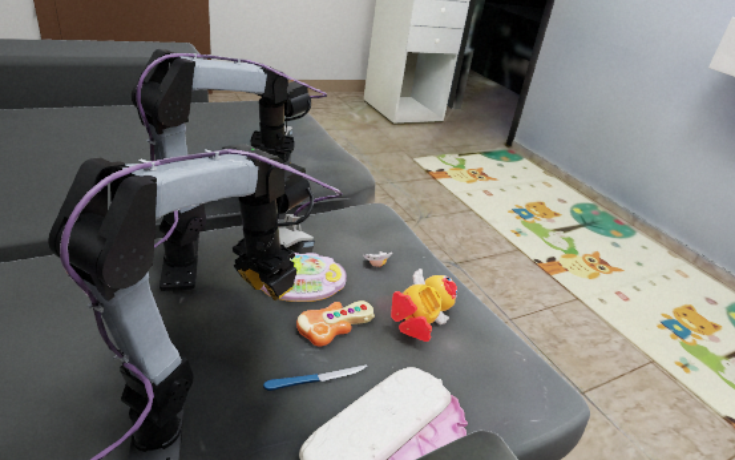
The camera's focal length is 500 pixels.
I'd like to know which is nearer the camera: the point at (655, 307) or the yellow toy duck at (435, 291). Return JSON.
=> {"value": "yellow toy duck at (435, 291)"}
I'd like to know which is nearer the camera: the point at (597, 422) or the blue handled knife at (320, 378). Return JSON.
=> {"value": "blue handled knife at (320, 378)"}
I'd like to know which is nearer the camera: the point at (415, 202) or the point at (453, 319). Return JSON.
=> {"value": "point at (453, 319)"}
I'd like to know which is nearer the camera: the point at (73, 451) or the point at (596, 301). Return JSON.
=> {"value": "point at (73, 451)"}
How far off is the point at (1, 56) from whoever took this picture (m)? Return JSON.
=> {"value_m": 1.76}
Using depth, how far is the point at (453, 319) from the blue handled knife at (320, 378) (m)? Return JSON.
=> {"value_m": 0.34}
How far is the point at (1, 56) located from the yellow toy duck at (435, 291) (m)? Return JSON.
=> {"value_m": 1.65}
